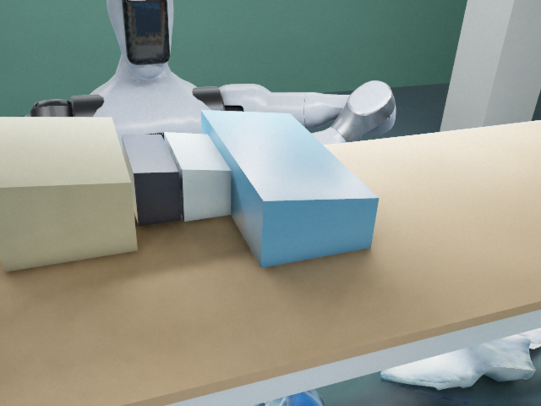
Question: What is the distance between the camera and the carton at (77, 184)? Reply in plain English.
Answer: Around 57.3 cm.

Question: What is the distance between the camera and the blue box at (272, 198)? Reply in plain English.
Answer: Around 58.4 cm.

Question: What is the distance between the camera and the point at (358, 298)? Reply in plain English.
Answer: Around 58.1 cm.

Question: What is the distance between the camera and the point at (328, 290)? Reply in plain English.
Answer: Around 59.0 cm.

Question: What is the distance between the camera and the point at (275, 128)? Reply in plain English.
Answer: Around 78.3 cm.

